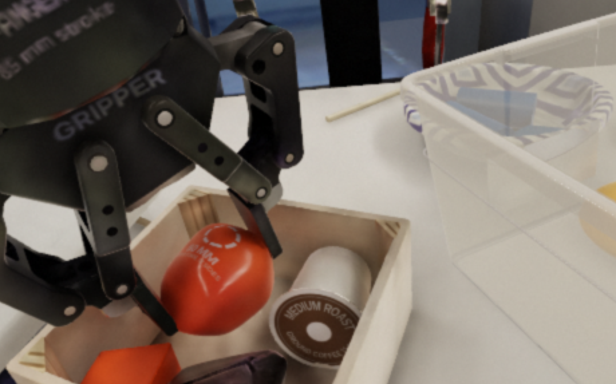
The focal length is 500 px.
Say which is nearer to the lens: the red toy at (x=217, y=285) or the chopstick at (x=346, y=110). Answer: the red toy
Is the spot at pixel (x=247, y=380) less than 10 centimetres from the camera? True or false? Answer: false
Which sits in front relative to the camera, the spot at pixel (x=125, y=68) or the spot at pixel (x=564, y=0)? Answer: the spot at pixel (x=125, y=68)
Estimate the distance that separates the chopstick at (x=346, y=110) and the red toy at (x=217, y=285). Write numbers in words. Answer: thirty centimetres
